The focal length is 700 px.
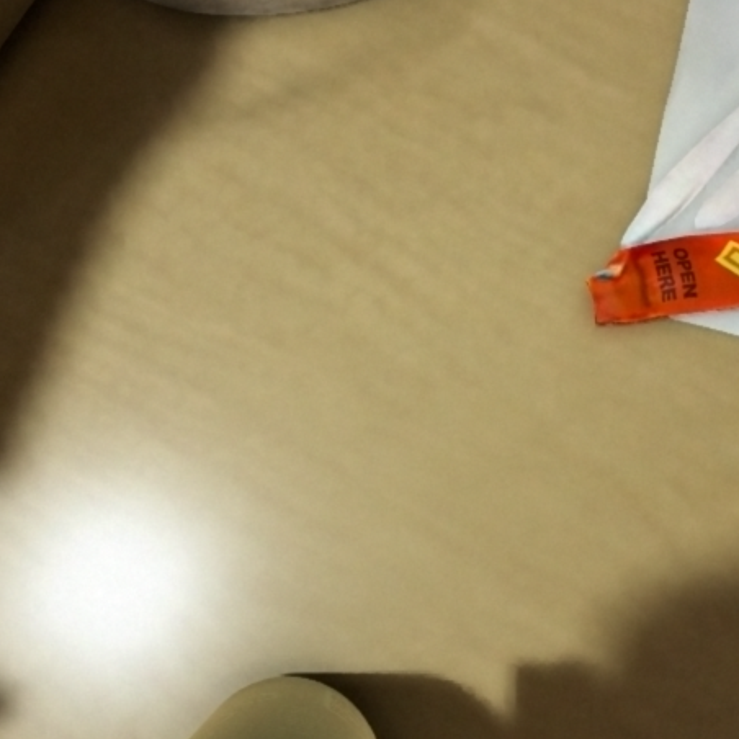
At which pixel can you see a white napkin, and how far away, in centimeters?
[730,59], 27.5 centimeters

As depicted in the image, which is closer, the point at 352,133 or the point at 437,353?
the point at 437,353

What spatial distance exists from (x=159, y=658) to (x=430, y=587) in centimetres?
8.7

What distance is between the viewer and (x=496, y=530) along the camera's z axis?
0.738ft

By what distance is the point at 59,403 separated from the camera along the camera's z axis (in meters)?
0.233

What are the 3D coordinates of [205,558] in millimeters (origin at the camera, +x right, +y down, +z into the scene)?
(-53, 61, 220)

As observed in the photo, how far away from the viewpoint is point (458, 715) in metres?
0.209

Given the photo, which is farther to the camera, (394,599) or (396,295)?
(396,295)

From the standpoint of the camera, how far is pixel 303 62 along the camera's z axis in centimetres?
27.3

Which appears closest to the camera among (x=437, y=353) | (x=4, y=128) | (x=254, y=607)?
(x=254, y=607)

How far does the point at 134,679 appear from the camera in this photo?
0.684ft

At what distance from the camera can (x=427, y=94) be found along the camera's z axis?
0.271 meters

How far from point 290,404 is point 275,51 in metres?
0.139

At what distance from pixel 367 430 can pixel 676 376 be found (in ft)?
0.347

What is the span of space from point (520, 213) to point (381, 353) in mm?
73

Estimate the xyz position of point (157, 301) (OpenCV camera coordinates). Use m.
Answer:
(-0.074, -0.023, 0.244)

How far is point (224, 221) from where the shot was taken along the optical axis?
25.3 cm

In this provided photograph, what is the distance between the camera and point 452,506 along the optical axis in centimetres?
22.7
